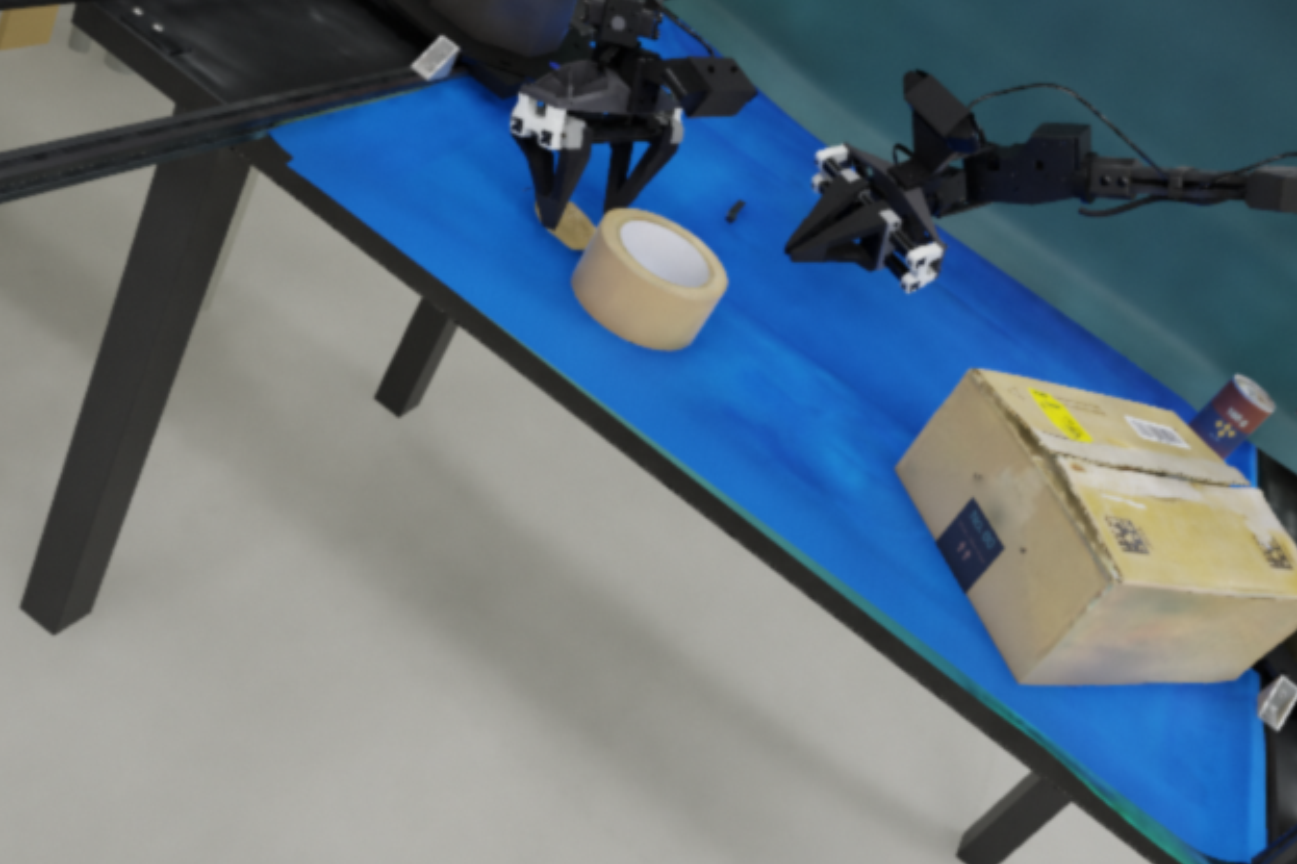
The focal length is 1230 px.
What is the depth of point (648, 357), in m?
0.92
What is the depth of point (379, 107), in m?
0.98
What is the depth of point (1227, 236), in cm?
135.8
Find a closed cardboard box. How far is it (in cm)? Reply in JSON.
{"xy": [1052, 500], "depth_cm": 85.2}
